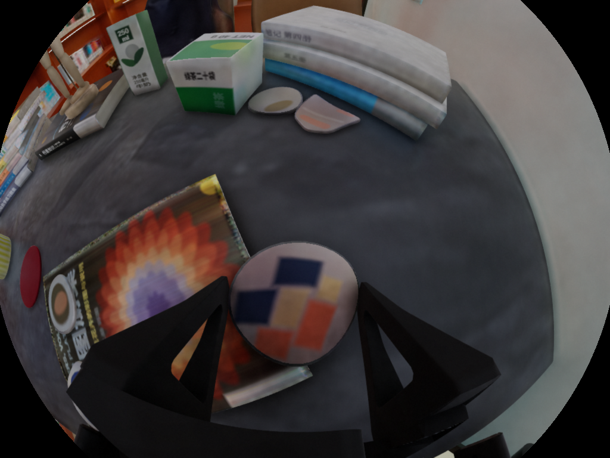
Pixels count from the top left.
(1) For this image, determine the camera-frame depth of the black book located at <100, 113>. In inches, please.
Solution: 7.2in from the camera.
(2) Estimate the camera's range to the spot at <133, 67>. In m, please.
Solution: I'd say 0.180m.
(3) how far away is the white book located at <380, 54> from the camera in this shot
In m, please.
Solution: It's about 0.166m away.
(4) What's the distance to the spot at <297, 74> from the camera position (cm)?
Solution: 23.1cm.
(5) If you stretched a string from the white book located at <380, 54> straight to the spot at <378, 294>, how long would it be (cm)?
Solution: Around 23.1cm, point to point.
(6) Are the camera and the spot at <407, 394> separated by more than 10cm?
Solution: no
